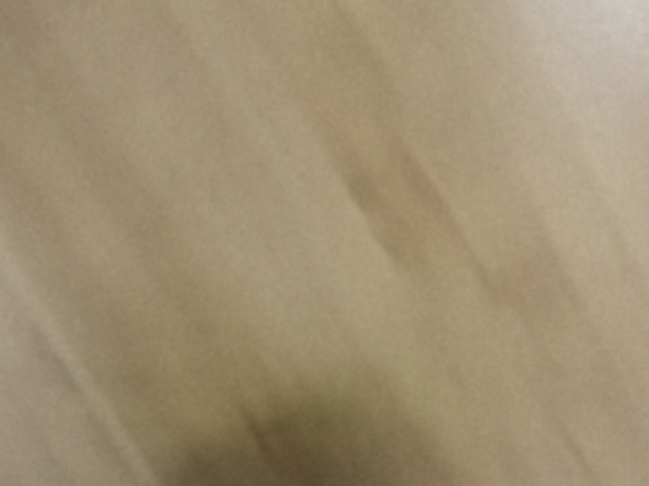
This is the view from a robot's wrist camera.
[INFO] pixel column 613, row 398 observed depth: 7.3in
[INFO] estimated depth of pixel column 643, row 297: 7.2in
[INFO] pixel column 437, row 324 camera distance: 7.2in
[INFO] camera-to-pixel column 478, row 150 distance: 6.9in
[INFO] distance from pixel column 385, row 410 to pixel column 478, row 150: 1.3in
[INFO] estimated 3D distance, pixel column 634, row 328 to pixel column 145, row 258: 2.2in
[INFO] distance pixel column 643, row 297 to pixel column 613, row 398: 0.5in
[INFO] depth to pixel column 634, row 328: 7.2in
